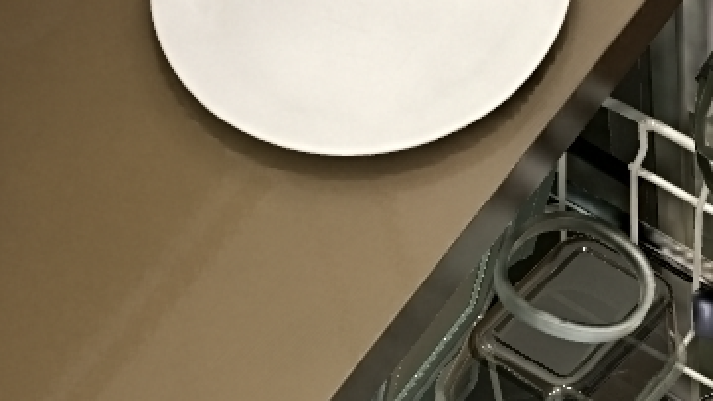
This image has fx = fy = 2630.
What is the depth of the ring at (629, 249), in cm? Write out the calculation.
Real span: about 9.2 cm
Edge pixels: (503, 241), (645, 312)
Apparent span = sqrt((645 - 503)^2 + (312 - 241)^2) = 159 px
Distance from the camera = focal length * real span / apparent span = 2630 * 9.2 / 159 = 152.2 cm
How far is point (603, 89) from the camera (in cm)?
126.5
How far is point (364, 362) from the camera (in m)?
1.18
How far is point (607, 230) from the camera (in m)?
1.49
